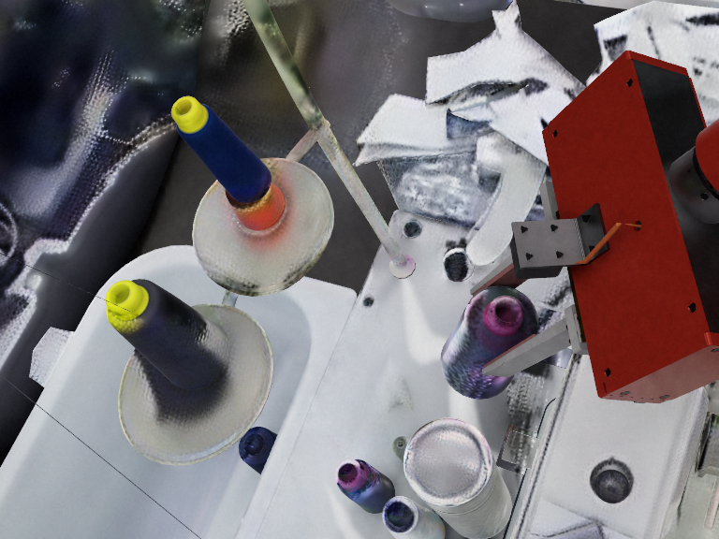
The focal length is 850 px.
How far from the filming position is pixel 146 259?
39.98 inches

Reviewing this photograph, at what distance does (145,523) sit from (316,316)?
1.340 ft

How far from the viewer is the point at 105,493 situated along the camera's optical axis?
1.06 metres

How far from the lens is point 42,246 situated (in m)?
1.58

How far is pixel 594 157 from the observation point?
44.5cm

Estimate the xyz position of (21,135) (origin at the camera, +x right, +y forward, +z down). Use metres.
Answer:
(-0.650, 1.625, -0.258)

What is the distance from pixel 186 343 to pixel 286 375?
57.9 cm

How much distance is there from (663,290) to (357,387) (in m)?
0.50

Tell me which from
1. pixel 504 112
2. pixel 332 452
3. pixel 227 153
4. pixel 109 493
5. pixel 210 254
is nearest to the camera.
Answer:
pixel 227 153

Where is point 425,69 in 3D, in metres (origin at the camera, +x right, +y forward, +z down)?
(0.144, 1.841, -0.435)

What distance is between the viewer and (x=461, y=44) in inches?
72.64

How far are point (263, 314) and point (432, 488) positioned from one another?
463 mm

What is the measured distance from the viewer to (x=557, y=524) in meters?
0.55

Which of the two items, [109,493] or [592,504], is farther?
[109,493]

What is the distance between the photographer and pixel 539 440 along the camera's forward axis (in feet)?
2.57

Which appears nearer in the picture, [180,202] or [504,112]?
[504,112]

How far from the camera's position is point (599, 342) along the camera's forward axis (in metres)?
0.42
